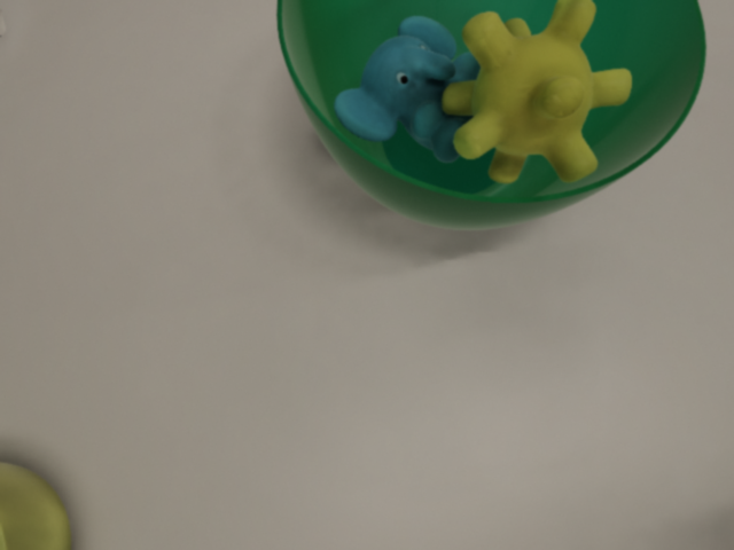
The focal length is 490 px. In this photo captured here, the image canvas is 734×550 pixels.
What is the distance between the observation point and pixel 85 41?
265mm

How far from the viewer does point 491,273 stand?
23.1cm

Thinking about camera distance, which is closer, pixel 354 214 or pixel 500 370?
pixel 500 370

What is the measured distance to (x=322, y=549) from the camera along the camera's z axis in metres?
0.195

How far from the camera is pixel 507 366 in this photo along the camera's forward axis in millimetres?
218

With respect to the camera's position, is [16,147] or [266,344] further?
[16,147]

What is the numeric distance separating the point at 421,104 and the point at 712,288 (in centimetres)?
16.2

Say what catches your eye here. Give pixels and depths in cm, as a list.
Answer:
- yellow spiky toy (524, 99): 17.8 cm

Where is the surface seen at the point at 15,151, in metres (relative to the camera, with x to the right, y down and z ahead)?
(-0.176, -0.062, 0.244)

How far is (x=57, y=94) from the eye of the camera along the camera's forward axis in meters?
0.255

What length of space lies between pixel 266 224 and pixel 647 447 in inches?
7.77

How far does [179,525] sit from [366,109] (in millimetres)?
194

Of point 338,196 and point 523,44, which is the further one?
point 338,196

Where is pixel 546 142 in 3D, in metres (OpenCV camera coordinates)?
(0.069, -0.051, 0.187)

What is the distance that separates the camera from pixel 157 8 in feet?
0.894

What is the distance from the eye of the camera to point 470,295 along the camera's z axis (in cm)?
22.8

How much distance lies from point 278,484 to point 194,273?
0.332 ft

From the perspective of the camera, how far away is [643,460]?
0.208 metres
